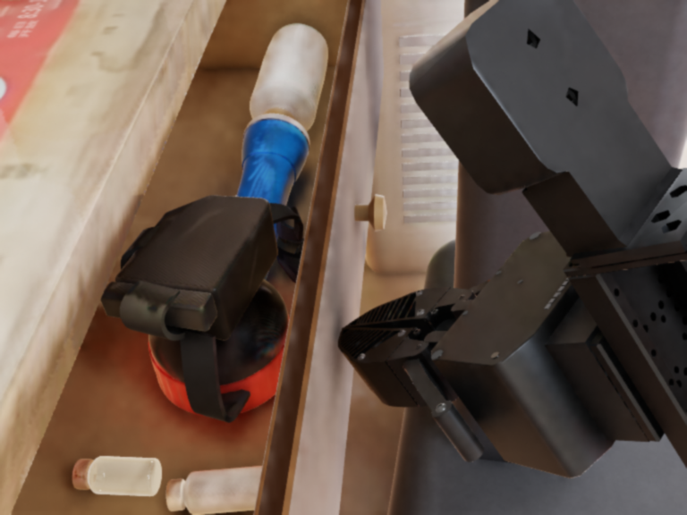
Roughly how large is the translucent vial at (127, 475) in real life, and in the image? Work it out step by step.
Physical span ≈ 4.4 cm
Edges: (72, 474), (161, 477)
Span in the image = √((161 - 72)² + (477 - 474)²) = 89 px
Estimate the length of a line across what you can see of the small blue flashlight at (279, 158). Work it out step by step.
Physical span ≈ 4.5 cm
Edges: (241, 152), (305, 163)
Span in the image = √((305 - 241)² + (163 - 152)²) = 65 px
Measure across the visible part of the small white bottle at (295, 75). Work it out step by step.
Physical span ≈ 5.0 cm
Edges: (261, 67), (323, 82)
Span in the image = √((323 - 261)² + (82 - 67)²) = 64 px
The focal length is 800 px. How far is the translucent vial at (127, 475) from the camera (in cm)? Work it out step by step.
Distance = focal length · physical span / span in the image = 800 · 4.4 / 89 = 39.6 cm
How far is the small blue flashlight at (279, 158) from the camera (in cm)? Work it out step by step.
Distance = focal length · physical span / span in the image = 800 · 4.5 / 65 = 55.4 cm
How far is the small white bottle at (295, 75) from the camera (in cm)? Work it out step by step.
Distance = focal length · physical span / span in the image = 800 · 5.0 / 64 = 62.5 cm
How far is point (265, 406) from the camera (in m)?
0.442
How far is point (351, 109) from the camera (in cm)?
44.8
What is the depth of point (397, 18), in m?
0.955
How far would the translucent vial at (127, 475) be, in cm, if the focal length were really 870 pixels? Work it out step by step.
Distance = focal length · physical span / span in the image = 870 · 4.4 / 89 = 43.0 cm
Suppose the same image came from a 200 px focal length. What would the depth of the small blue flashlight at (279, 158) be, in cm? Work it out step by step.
Distance = focal length · physical span / span in the image = 200 · 4.5 / 65 = 13.8 cm
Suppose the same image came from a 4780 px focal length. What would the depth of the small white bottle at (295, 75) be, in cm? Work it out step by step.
Distance = focal length · physical span / span in the image = 4780 · 5.0 / 64 = 373.4 cm
